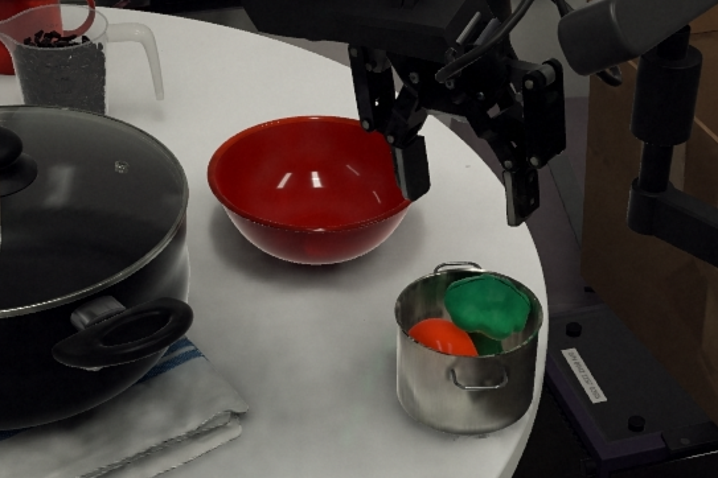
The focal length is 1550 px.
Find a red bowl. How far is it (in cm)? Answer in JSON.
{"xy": [270, 189], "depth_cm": 118.3}
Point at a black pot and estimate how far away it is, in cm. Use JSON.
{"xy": [42, 345], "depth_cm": 91.0}
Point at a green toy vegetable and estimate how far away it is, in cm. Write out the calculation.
Pixel: (471, 307)
Opposite edges: (464, 278), (510, 334)
Size in the image = √((510 − 464)² + (334 − 278)²) = 72 px
Physical size ≈ 4.7 cm
Depth = focal length × physical size ÷ size in the image = 1550 × 4.7 ÷ 72 = 101.2 cm
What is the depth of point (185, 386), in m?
0.997
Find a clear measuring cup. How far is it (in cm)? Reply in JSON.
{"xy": [65, 68], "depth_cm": 122.1}
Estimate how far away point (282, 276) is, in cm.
111.4
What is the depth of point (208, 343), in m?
1.047
